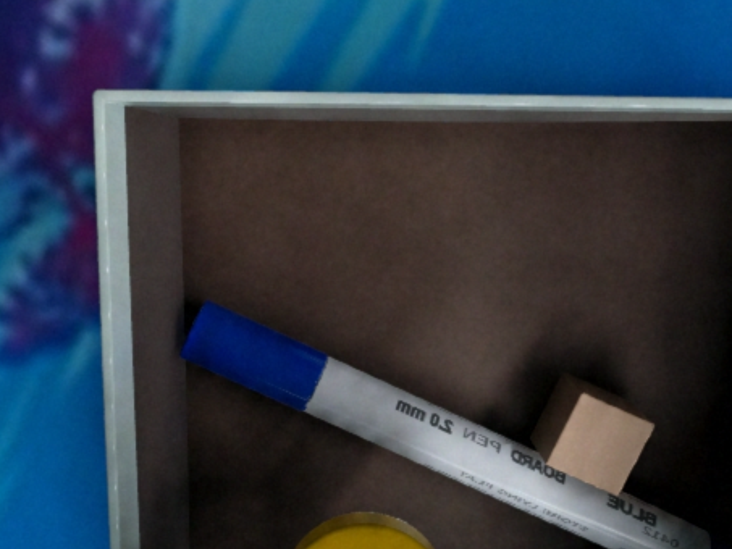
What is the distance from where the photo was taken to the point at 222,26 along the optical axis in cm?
22.8

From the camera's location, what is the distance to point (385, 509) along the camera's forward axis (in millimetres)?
245

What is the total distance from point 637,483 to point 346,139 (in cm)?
11.6

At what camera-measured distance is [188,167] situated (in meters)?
0.231

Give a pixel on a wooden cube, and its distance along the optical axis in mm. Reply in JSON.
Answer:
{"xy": [605, 452], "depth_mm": 223}

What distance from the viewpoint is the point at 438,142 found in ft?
0.760

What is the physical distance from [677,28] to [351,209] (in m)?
0.090

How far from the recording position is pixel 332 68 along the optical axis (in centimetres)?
23.0

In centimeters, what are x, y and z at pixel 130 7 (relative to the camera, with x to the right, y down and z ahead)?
(-5.6, -6.3, 22.7)

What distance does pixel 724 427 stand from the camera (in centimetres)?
24.4

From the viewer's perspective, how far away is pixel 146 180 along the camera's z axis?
194 millimetres

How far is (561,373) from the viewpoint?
0.790 feet

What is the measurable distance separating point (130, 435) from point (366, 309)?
0.076 metres

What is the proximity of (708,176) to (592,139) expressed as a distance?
3.0 cm

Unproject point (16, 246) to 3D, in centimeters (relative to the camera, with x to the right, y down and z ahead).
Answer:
(-8.7, -0.7, 23.5)
